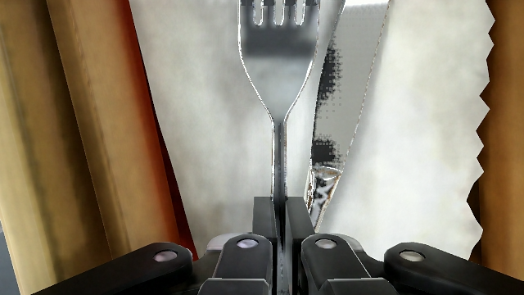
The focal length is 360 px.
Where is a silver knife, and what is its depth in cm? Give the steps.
Location: (354, 52)
Endpoints: (315, 106), (359, 118)
Apparent size = √((359 - 315)² + (118 - 106)²) = 46 px
True size ≈ 1.9 cm
Depth = focal length × true size / apparent size = 360 × 1.9 / 46 = 14.9 cm
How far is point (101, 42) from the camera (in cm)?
11.5
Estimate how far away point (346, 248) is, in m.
0.083
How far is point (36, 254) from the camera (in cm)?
9.6
